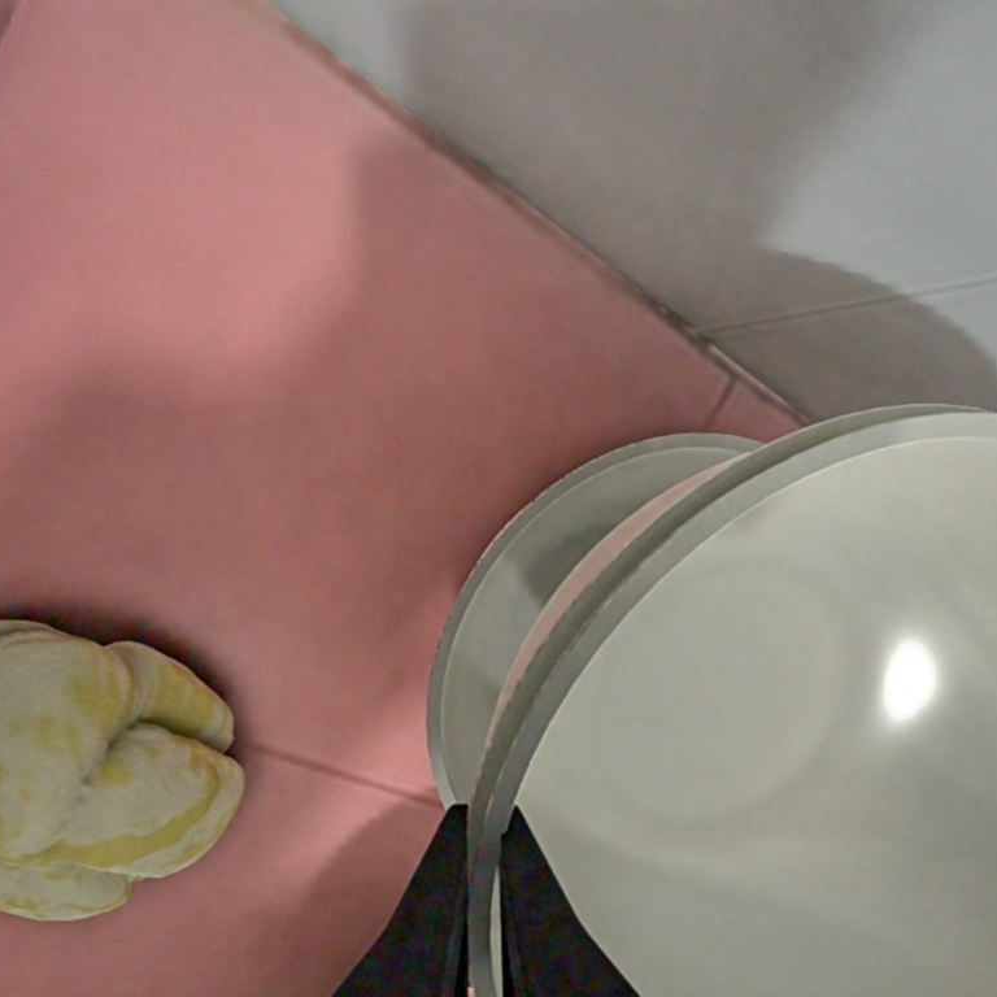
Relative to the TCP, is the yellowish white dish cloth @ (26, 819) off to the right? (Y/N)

N.

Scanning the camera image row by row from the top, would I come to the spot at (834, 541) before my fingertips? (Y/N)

Y.

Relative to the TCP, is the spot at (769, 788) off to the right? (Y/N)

Y.

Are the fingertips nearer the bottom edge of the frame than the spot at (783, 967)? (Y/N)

N.

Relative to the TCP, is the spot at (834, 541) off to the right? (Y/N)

Y.

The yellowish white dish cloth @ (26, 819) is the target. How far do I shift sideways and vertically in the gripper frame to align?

It's 0.119 meters left and 0.036 meters down.

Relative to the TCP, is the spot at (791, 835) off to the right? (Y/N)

Y.

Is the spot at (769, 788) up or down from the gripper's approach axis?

Move down.

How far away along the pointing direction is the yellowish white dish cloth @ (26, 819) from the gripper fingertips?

0.040 meters along the approach axis.

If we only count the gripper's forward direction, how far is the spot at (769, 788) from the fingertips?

Approx. 0.055 meters.

